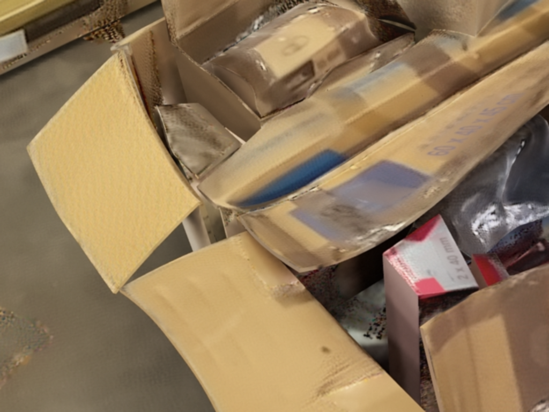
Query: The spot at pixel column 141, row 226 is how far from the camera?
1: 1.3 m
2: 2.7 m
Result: 1
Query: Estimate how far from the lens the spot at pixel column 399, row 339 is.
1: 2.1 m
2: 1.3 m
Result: 2
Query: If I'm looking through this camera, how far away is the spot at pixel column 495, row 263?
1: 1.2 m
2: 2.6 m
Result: 1
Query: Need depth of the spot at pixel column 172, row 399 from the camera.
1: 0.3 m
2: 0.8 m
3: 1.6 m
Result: 3
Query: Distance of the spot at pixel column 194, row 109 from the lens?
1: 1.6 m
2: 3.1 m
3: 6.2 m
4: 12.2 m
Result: 1
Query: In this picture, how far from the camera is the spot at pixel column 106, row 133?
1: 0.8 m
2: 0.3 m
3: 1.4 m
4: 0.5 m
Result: 3
